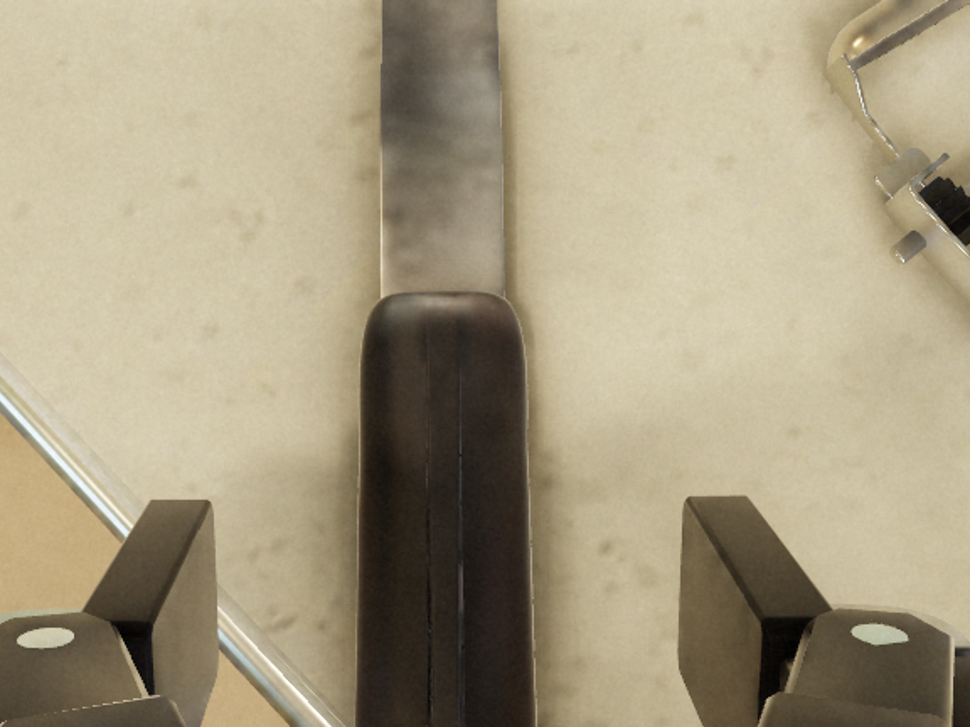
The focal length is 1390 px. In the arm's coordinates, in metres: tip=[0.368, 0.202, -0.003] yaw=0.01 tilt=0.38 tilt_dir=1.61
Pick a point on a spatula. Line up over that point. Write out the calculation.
Spatula: pixel (447, 440)
Going straight down, the gripper lands at: (445, 579)
Gap right in the picture ~ 0.000 m
Gap up in the picture ~ 0.022 m
Picture right, in the arm's axes = (cos(yaw), sin(yaw)) = (cos(0.01), sin(0.01)) = (1.000, 0.010)
Picture up, in the arm's axes = (-sin(yaw), cos(yaw)) = (-0.010, 1.000)
Move = gap right * picture right + gap up * picture up = 0.000 * (1.000, 0.010) + 0.022 * (-0.010, 1.000) = (0.000, 0.022) m
New position = tip + move = (0.368, 0.202) + (0.000, 0.022) = (0.368, 0.224) m
Distance to move = sqrt(0.000**2 + 0.022**2) = 0.022 m
Lined up before the move (within 0.02 m)? 0.022 >= 0.02, so no
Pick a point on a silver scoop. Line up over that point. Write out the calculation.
Silver scoop: pixel (933, 222)
Going straight down, the gripper lands at: (445, 579)
Gap right in the picture ~ 0.081 m
Gap up in the picture ~ 0.058 m
Picture right, in the arm's axes = (cos(yaw), sin(yaw)) = (cos(0.01), sin(0.01)) = (1.000, 0.010)
Picture up, in the arm's axes = (-sin(yaw), cos(yaw)) = (-0.010, 1.000)
Move = gap right * picture right + gap up * picture up = 0.081 * (1.000, 0.010) + 0.058 * (-0.010, 1.000) = (0.080, 0.059) m
New position = tip + move = (0.368, 0.202) + (0.080, 0.059) = (0.448, 0.261) m
Distance to move = sqrt(0.080**2 + 0.059**2) = 0.099 m
Lined up before the move (within 0.02 m)? 0.099 >= 0.02, so no
